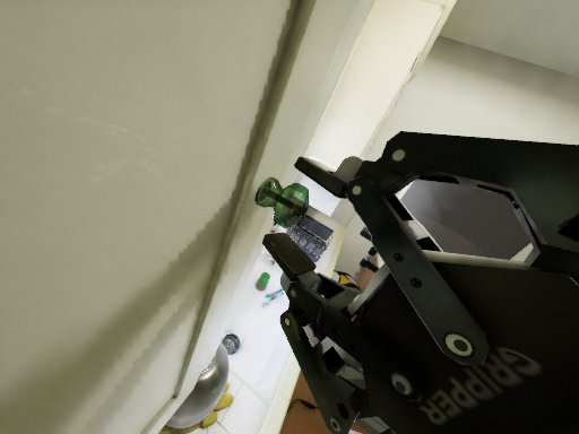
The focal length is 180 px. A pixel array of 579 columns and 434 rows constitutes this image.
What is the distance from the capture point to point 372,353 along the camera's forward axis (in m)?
0.070

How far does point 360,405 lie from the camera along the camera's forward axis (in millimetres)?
84

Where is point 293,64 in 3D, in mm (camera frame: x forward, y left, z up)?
(81, -2, 67)

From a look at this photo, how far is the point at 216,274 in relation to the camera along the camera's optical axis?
0.459 ft

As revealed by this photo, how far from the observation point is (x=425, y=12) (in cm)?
86.9

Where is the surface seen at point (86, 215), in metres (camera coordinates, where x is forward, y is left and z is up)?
(0.051, 0.056, 0.000)

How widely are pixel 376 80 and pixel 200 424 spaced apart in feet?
5.157

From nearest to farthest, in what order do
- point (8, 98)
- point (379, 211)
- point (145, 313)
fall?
point (8, 98)
point (379, 211)
point (145, 313)

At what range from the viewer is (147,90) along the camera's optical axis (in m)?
0.048

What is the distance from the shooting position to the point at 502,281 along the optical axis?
0.171 ft

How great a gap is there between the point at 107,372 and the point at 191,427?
0.637 meters

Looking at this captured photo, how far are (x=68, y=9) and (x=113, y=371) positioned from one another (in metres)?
0.151

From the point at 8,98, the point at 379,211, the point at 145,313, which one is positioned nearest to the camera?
the point at 8,98

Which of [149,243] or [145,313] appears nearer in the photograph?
[149,243]

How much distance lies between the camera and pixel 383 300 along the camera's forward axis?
0.243 ft

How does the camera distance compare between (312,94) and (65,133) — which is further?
(312,94)

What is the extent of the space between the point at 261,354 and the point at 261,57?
107.2 centimetres

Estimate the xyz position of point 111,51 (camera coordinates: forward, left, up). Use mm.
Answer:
(39, 38, 35)

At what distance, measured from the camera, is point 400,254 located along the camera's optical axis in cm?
6.3

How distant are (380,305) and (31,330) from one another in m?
0.116

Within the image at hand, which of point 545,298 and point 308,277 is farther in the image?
point 308,277

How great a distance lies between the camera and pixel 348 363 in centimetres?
10.3

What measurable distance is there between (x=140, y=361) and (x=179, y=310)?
3.7 centimetres
